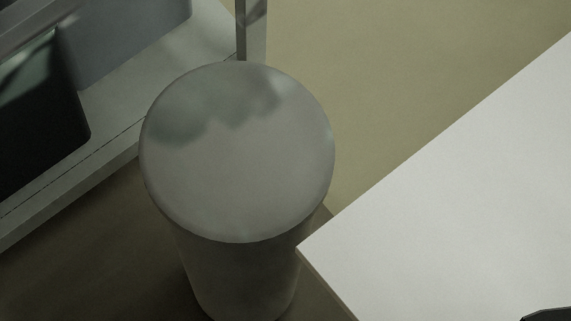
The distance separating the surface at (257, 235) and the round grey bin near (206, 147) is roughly 0.14 m.
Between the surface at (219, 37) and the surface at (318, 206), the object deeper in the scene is the surface at (219, 37).
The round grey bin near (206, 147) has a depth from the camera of 1.45 m.
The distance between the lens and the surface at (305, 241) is 1.31 m.
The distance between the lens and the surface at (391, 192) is 1.34 m.
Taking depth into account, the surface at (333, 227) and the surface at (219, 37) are 0.86 m apart.
